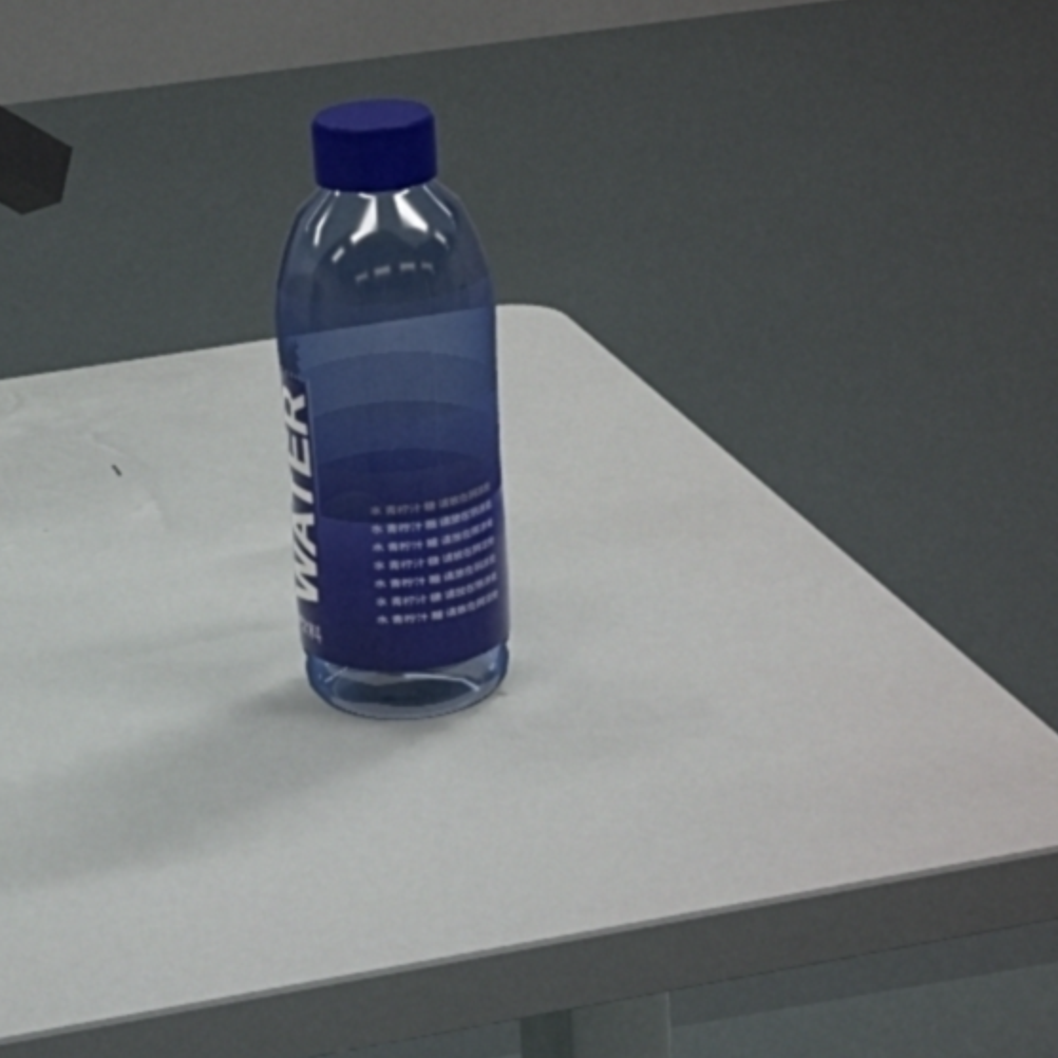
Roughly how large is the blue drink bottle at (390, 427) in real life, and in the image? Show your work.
Actual span ~ 21.0 cm
Edges: (374, 99), (405, 719)
Apparent span = sqrt((405 - 374)**2 + (719 - 99)**2) = 621 px
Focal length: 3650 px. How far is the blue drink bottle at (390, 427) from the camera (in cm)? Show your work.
Depth = focal length * actual span / apparent span = 3650 * 21.0 / 621 = 123.4 cm
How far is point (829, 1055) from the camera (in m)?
2.597
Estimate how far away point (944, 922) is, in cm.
111.7
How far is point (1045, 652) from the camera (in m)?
3.228
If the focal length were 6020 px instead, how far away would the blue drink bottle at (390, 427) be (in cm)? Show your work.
Depth = focal length * actual span / apparent span = 6020 * 21.0 / 621 = 203.6 cm
